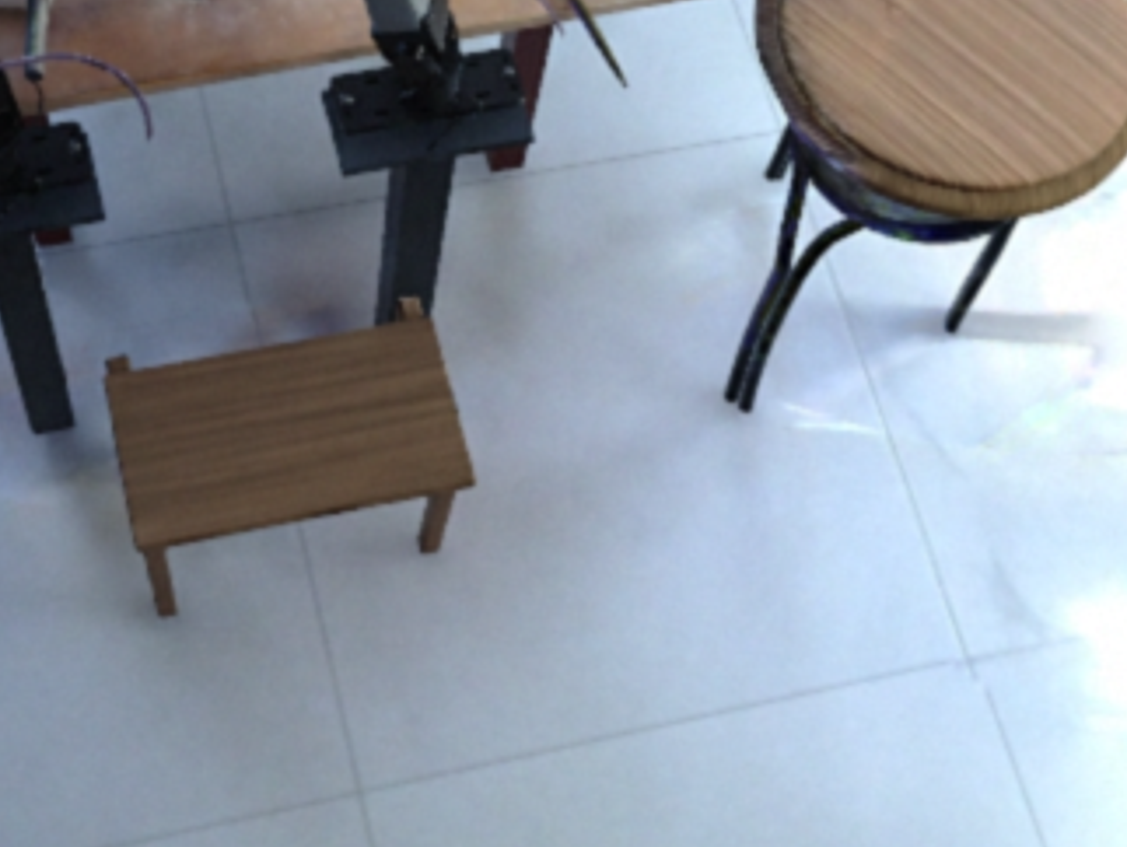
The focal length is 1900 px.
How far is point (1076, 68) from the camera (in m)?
2.052
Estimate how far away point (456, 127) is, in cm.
202.1
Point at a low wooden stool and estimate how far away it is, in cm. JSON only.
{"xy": [281, 432], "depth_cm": 212.9}
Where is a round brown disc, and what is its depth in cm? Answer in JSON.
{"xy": [768, 8], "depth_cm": 207.5}
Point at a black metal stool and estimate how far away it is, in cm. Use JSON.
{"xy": [747, 358], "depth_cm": 243.8}
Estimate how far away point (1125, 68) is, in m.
2.060
